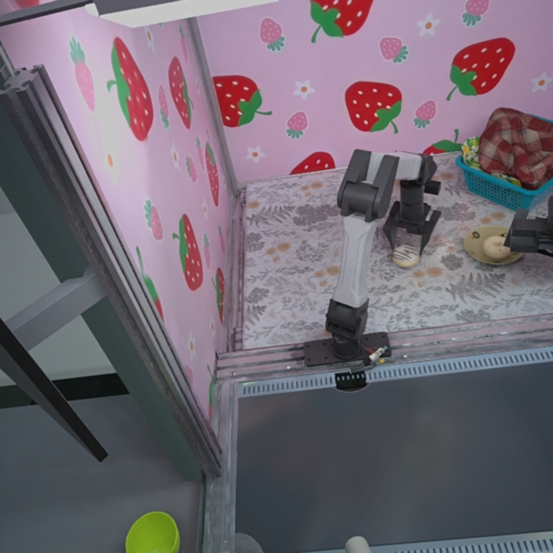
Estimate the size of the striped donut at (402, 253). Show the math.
True span ≈ 7.0 cm
Opposite edges: (391, 255), (418, 255)
Span in pixels = 418 − 391 = 27 px
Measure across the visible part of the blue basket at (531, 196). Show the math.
True span ≈ 22.6 cm
Opposite edges: (464, 176), (545, 197)
Span in pixels = √((545 − 464)² + (197 − 176)²) = 84 px
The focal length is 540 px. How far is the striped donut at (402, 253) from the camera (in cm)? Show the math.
Depth = focal length × true span / span in pixels = 540 × 7.0 / 27 = 140.0 cm
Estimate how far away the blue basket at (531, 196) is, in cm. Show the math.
Depth = focal length × true span / span in pixels = 540 × 22.6 / 84 = 145.3 cm
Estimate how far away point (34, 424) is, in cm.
125.7
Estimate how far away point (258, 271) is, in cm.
150.3
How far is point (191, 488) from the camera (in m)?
1.085
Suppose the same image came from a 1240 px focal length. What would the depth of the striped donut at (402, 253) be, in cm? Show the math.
Depth = focal length × true span / span in pixels = 1240 × 7.0 / 27 = 321.5 cm
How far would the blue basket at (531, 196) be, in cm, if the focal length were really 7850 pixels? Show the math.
Depth = focal length × true span / span in pixels = 7850 × 22.6 / 84 = 2112.0 cm
